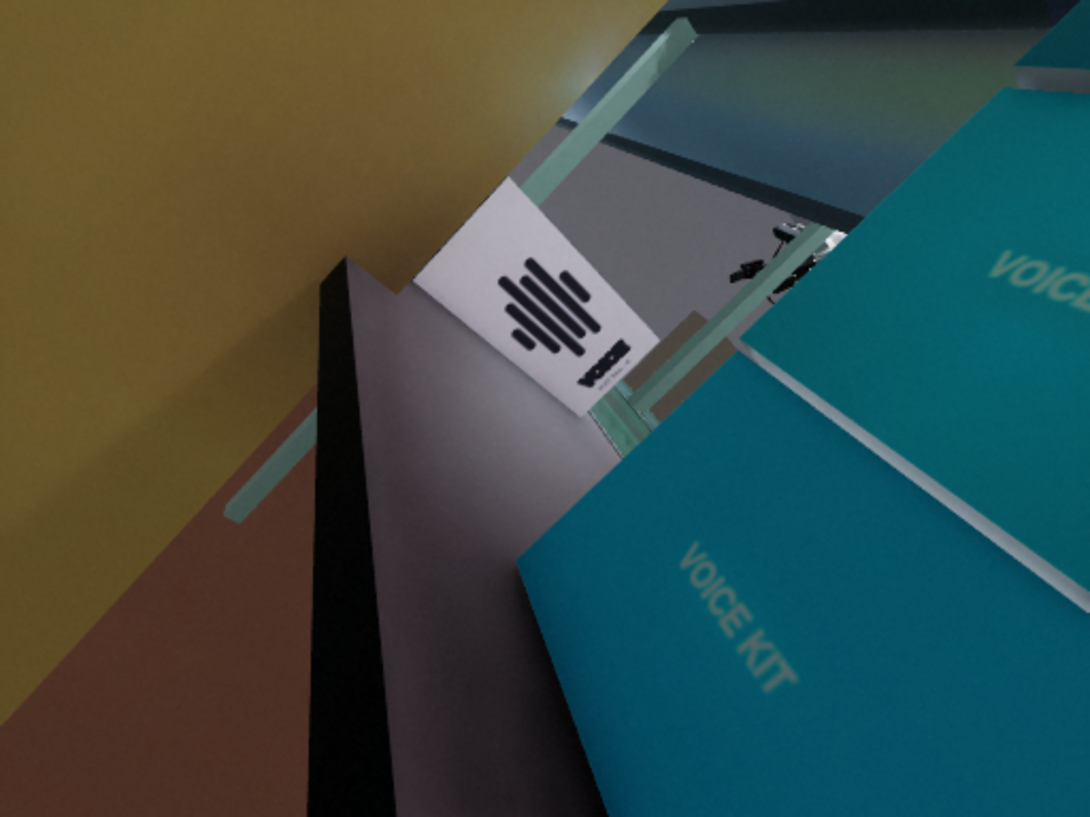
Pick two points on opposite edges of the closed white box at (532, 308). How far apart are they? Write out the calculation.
True size ≈ 10.8 cm
Endpoints: (495, 346), (584, 257)
Size in pixels = √((584 - 495)² + (346 - 257)²) = 126 px
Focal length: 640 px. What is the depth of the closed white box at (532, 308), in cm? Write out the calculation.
Distance = focal length · true size / size in pixels = 640 · 10.8 / 126 = 54.9 cm
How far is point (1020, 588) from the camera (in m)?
0.126
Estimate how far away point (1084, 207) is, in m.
0.157
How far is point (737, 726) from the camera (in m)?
0.148
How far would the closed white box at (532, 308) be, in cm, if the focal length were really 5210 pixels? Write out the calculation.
Distance = focal length · true size / size in pixels = 5210 · 10.8 / 126 = 446.6 cm
